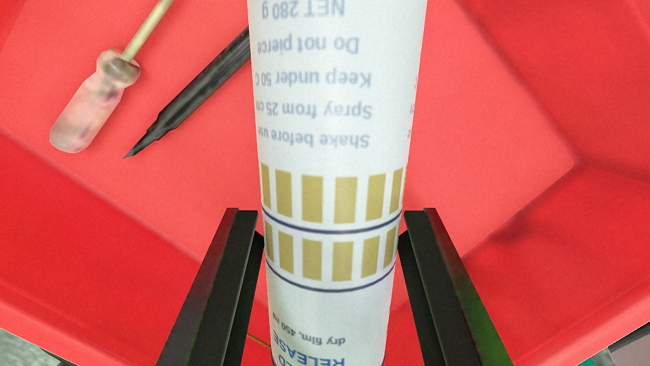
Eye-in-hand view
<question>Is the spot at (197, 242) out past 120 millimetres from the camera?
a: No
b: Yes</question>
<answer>b</answer>
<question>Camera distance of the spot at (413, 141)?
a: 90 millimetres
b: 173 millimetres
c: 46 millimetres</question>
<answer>b</answer>
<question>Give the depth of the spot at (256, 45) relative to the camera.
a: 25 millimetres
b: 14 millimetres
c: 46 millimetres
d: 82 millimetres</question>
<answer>d</answer>
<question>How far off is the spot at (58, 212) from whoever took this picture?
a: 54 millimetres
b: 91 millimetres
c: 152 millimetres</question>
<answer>c</answer>
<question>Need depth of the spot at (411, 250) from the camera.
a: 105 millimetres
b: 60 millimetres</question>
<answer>a</answer>
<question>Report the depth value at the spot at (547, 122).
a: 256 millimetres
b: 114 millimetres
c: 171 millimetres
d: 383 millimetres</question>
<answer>c</answer>
